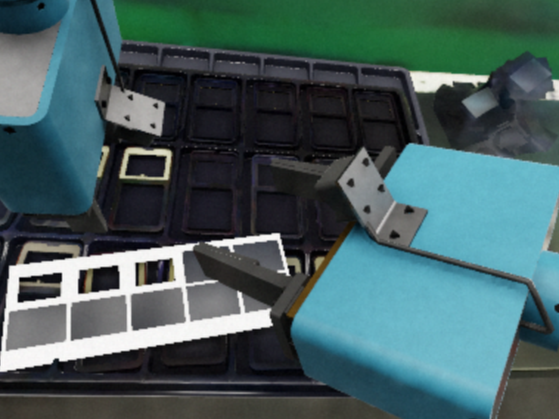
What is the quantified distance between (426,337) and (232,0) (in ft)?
2.273

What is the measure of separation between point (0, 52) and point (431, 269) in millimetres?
213

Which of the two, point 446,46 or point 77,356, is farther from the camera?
point 446,46

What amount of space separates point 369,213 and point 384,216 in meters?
0.013

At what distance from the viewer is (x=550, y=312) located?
192 mm

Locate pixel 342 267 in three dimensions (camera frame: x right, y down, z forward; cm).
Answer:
(2.9, 2.7, 22.0)

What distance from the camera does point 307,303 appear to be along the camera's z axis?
0.210m

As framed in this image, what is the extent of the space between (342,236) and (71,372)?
24.4 centimetres

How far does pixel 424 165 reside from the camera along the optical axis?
0.856 ft

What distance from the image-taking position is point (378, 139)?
0.553 metres

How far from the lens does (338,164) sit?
0.765 ft

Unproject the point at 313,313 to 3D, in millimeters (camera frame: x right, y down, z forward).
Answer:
(15, 44, 205)

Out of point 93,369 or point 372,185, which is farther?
point 93,369

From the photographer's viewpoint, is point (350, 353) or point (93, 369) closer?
point (350, 353)

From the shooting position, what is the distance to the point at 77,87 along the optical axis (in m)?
0.246

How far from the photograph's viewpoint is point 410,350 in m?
0.182

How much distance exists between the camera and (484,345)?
0.177 meters
